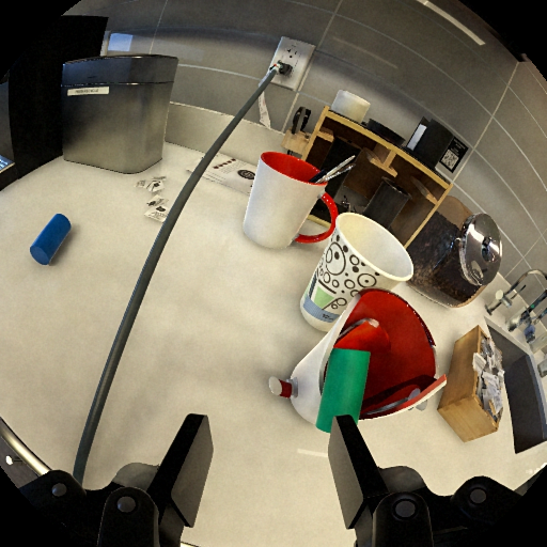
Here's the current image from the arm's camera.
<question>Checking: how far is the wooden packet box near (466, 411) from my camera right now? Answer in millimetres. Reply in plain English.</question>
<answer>Around 184 mm.</answer>
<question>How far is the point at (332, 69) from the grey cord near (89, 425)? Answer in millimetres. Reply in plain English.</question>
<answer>596 mm or so.</answer>
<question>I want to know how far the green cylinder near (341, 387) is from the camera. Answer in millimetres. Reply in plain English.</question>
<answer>I'd estimate 134 mm.</answer>
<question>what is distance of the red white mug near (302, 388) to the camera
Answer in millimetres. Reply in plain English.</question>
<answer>About 170 mm from the camera.</answer>
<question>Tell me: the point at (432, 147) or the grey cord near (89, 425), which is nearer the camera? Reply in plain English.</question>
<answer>I'd say the grey cord near (89, 425).</answer>
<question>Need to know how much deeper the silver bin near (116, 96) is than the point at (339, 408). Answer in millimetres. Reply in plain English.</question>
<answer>It's 100 mm deeper.</answer>
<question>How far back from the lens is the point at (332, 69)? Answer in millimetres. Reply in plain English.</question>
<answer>320 mm from the camera.</answer>
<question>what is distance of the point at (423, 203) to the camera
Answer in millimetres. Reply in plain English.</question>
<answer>Roughly 365 mm.</answer>
